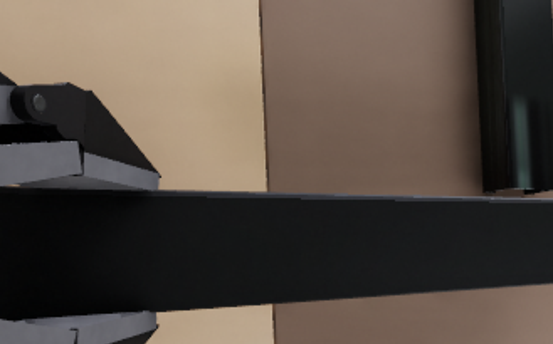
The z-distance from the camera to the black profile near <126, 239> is sixteen centimetres.
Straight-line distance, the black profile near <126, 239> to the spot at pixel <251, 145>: nine centimetres.
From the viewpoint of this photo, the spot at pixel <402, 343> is twenty-three centimetres away.
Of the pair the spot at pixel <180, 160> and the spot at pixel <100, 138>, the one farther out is the spot at pixel <180, 160>.
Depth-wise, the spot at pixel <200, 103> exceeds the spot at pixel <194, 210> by six centimetres.
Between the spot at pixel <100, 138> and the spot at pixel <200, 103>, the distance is nine centimetres.
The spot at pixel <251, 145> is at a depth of twenty-three centimetres.
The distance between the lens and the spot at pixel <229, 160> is twenty-three centimetres.
